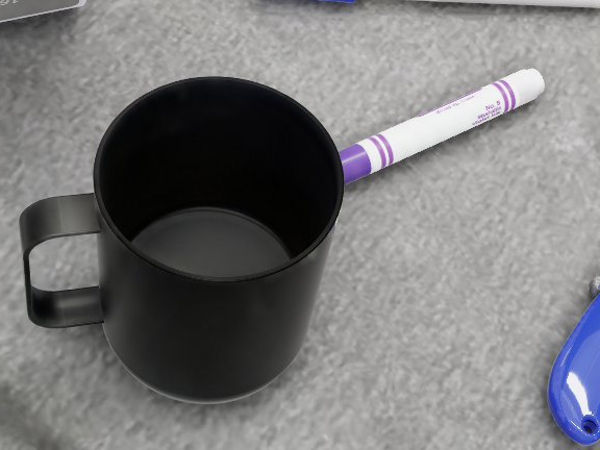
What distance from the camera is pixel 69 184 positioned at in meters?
0.603

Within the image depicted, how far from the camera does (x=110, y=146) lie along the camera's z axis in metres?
0.495

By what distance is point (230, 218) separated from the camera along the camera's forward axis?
22.22 inches

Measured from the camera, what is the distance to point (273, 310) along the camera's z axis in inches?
19.34

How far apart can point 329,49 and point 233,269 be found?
0.479 feet

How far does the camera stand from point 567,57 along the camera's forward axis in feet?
2.193

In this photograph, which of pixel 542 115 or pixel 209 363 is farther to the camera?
pixel 542 115

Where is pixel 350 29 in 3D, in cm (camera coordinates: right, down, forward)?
(2.3, -8.8, 66.4)

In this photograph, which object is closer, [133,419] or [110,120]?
[133,419]

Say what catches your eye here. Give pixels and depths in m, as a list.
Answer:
- black cup (175,184): 0.550 m
- purple marker (413,132): 0.617 m

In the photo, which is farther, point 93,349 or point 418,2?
point 418,2

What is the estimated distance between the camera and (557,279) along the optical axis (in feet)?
1.981

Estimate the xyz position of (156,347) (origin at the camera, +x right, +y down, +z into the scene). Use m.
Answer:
(-0.050, 0.042, 0.511)

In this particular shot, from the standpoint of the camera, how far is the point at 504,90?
24.99 inches

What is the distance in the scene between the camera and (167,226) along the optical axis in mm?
559

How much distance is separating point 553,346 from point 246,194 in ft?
0.455

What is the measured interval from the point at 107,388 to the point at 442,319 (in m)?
0.136

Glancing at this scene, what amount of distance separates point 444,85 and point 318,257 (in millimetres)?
192
